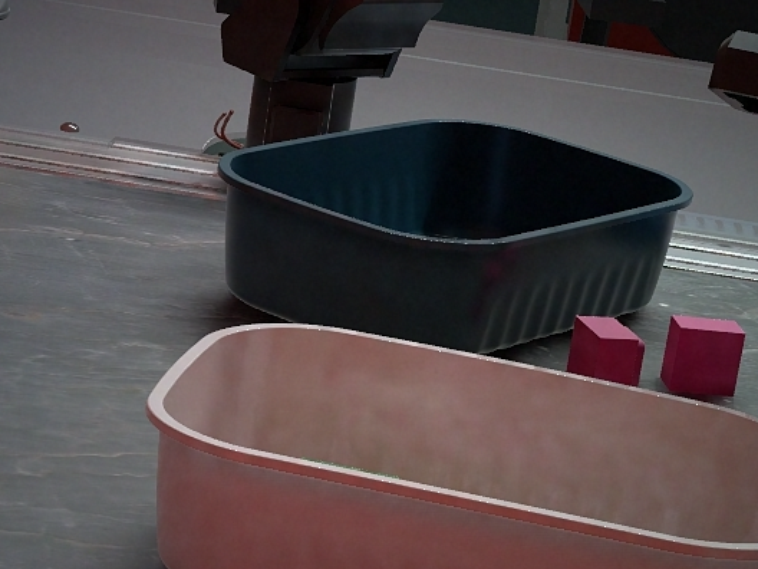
Input: Ignore everything else; how wide is the pink toy brick located at (691, 352) (cm)? Roughly is fine. Just the number.
Output: 4
Input: Who is nearer to the camera, the pink toy brick located at (691, 352) or the container located at (518, 474)?
Output: container
